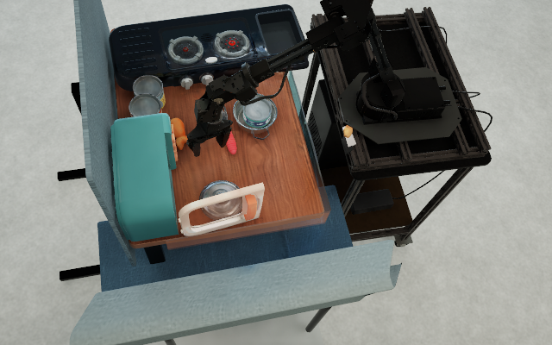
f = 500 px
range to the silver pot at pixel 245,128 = 114.0 centimeters.
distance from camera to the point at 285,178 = 111.1 centimeters.
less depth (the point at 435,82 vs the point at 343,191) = The point at 435,82.
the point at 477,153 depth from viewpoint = 120.3 centimeters.
